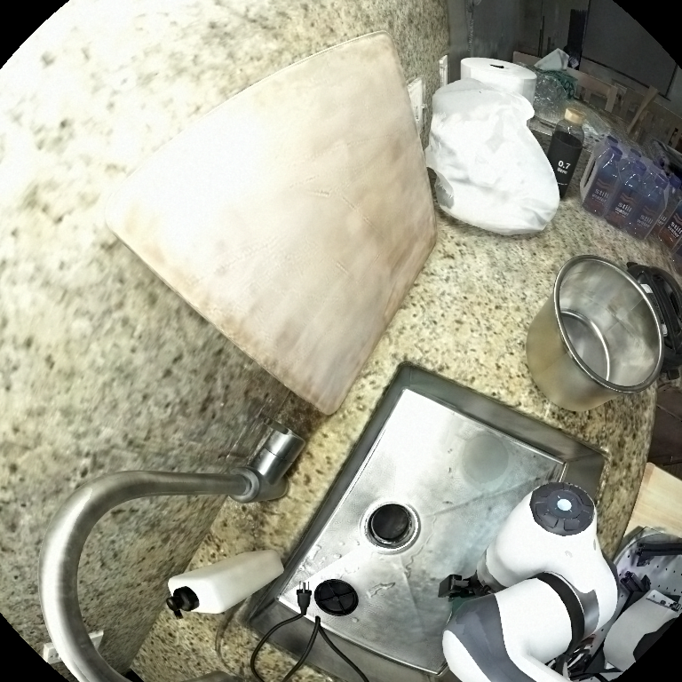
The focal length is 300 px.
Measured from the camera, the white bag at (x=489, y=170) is 391 mm away.
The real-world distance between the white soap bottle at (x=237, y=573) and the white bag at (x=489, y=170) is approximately 659 mm.
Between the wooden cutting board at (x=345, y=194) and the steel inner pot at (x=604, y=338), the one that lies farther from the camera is the steel inner pot.
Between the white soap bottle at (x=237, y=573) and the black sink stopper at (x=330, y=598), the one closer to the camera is the white soap bottle.
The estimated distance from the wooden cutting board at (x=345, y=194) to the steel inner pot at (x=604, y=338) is 481 mm.
